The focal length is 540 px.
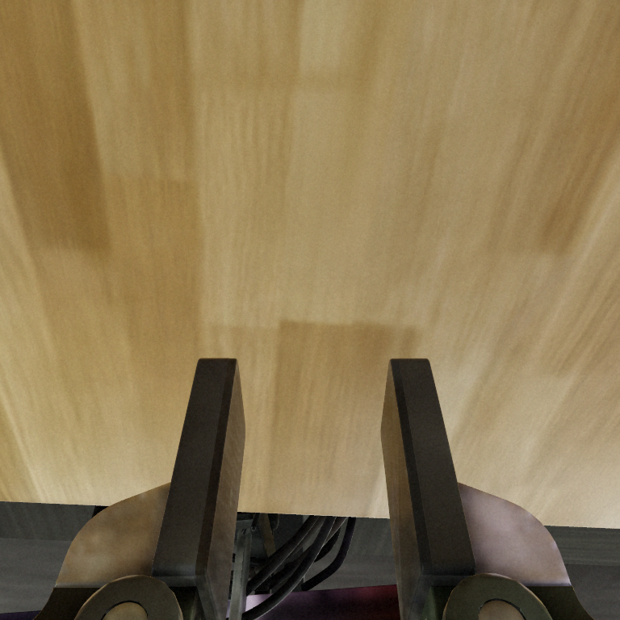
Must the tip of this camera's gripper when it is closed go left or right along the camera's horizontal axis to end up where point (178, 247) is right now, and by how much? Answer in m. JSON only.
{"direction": "left", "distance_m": 0.042}

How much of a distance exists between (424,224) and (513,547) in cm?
11.3

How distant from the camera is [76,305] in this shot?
185 millimetres

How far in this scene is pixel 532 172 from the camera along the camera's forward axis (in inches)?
6.16

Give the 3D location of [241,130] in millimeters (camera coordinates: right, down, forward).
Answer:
(-19, -49, 148)

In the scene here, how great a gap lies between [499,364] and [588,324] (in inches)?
1.35

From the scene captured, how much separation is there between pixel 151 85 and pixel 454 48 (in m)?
0.078

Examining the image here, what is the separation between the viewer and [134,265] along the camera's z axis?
0.175 metres

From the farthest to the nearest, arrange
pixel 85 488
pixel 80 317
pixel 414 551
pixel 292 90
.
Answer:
1. pixel 85 488
2. pixel 80 317
3. pixel 292 90
4. pixel 414 551

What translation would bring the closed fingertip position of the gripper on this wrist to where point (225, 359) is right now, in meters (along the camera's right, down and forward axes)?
(-0.015, -0.007, -0.008)

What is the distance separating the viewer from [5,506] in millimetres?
1603

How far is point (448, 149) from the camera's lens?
15.2 centimetres

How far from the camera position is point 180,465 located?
76 mm

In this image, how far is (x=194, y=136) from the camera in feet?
0.487

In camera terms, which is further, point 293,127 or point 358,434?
point 358,434

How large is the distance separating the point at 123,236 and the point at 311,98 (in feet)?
0.236

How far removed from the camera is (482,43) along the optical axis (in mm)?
135

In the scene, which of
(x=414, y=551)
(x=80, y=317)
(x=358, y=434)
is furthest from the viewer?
(x=358, y=434)

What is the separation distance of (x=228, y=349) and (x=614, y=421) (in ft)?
0.543

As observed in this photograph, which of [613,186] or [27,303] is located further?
[27,303]

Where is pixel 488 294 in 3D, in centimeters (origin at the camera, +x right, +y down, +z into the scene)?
(6.1, -0.5, 18.5)

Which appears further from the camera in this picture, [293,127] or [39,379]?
[39,379]

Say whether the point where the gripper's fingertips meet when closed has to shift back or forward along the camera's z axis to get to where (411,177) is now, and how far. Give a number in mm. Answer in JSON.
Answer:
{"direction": "forward", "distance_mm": 56}

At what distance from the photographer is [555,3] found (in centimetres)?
12.9

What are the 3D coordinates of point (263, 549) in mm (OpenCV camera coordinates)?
(-32, 164, 368)

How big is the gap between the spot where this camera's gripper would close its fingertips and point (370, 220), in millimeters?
80
